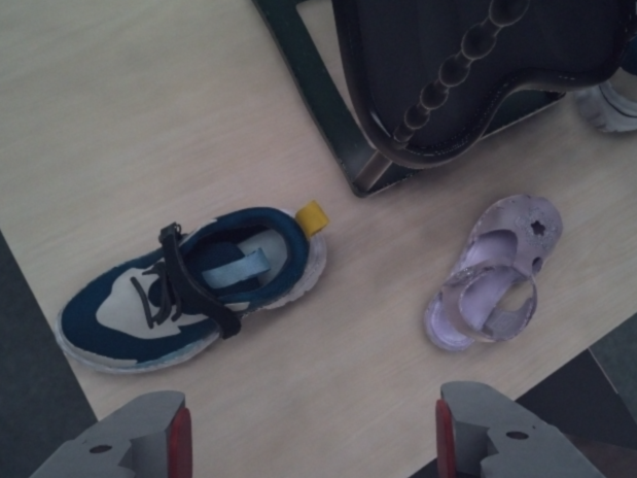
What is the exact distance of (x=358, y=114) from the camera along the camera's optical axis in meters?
0.379

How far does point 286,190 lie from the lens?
1.554 feet

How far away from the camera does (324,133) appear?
1.576ft

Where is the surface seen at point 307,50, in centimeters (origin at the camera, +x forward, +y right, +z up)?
(50.6, -1.1, 18.9)

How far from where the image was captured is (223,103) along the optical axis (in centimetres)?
48.1

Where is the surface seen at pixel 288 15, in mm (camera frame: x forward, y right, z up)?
(511, -30, 227)

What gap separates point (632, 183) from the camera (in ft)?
1.796

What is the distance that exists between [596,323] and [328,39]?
0.395m

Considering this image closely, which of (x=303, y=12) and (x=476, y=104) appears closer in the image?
(x=476, y=104)

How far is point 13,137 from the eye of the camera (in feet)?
1.437

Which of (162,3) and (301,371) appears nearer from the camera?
(301,371)

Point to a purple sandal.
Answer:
[529,233]

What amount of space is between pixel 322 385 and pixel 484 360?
0.157m

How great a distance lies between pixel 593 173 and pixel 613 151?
0.130 feet

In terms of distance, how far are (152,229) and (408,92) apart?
0.246m

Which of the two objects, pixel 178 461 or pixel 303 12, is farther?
pixel 303 12

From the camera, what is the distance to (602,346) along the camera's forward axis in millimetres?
1198

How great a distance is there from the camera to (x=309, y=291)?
1.498ft
